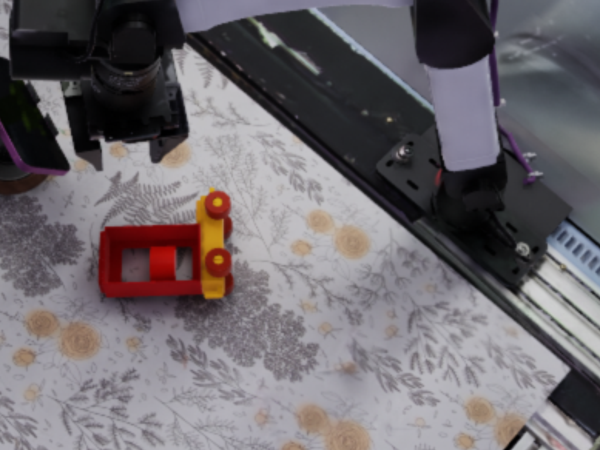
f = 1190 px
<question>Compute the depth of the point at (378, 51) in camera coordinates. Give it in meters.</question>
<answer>1.39 m</answer>
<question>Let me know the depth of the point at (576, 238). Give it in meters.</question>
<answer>1.32 m</answer>
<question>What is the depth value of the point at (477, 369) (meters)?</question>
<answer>1.22 m</answer>
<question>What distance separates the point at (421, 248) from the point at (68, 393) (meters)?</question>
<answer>0.40 m</answer>
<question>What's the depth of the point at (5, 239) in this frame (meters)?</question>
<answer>1.20 m</answer>
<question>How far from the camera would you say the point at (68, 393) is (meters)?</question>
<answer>1.14 m</answer>
